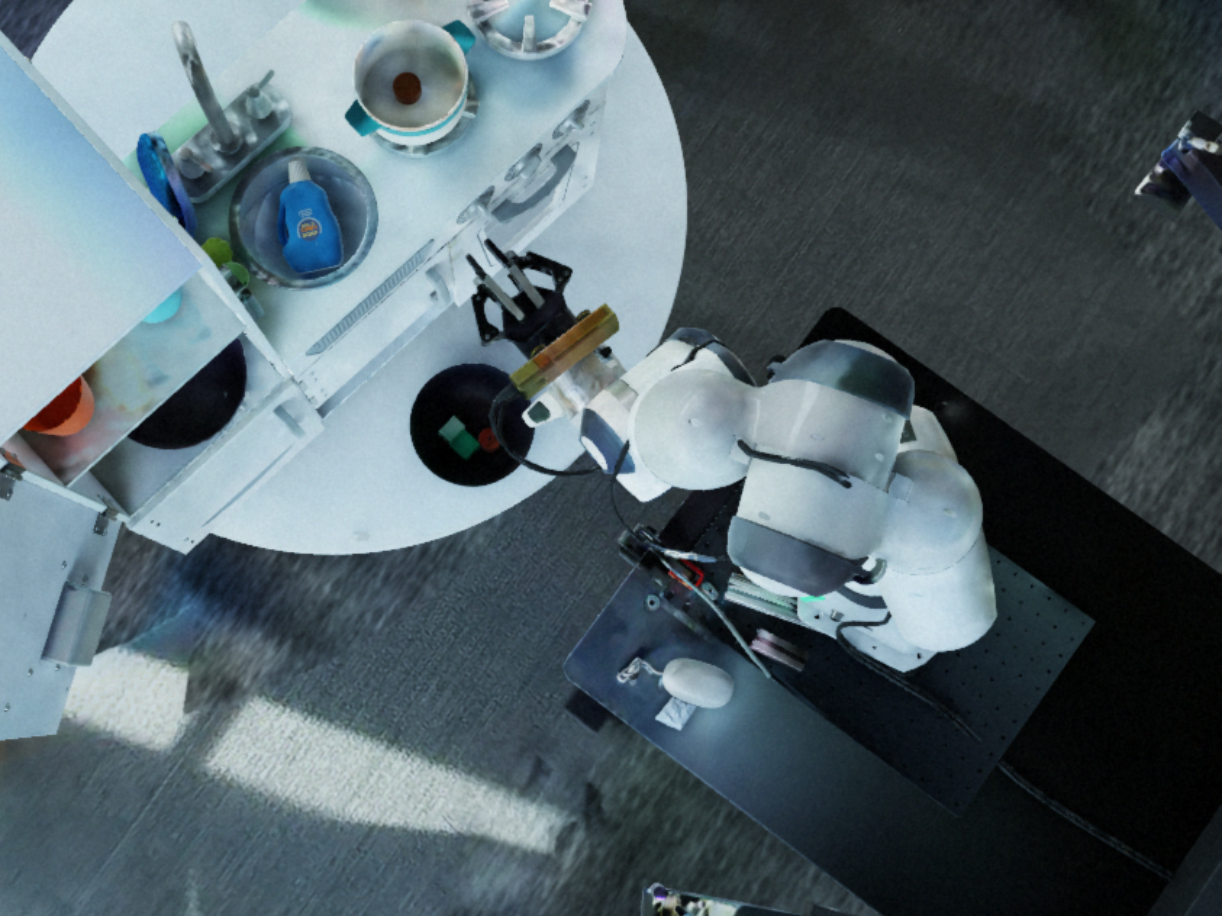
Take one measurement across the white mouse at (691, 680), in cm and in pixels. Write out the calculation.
True size ≈ 12.9 cm
Edges: (632, 662), (731, 693)
Apparent size = √((731 - 632)² + (693 - 662)²) = 104 px
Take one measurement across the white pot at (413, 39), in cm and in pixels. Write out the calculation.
True size ≈ 13.0 cm
Edges: (400, 143), (418, 20)
Apparent size = √((418 - 400)² + (143 - 20)²) = 124 px
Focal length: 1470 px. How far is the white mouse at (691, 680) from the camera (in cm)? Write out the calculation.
Distance = focal length · true size / apparent size = 1470 · 12.9 / 104 = 182.3 cm
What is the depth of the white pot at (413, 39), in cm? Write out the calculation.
Distance = focal length · true size / apparent size = 1470 · 13.0 / 124 = 154.1 cm
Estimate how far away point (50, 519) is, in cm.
143.7
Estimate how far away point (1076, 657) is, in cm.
184.4
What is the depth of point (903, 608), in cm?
144.9
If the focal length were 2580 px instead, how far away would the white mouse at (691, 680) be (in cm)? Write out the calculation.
Distance = focal length · true size / apparent size = 2580 · 12.9 / 104 = 320.0 cm
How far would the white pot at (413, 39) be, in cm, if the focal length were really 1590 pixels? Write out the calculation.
Distance = focal length · true size / apparent size = 1590 · 13.0 / 124 = 166.7 cm
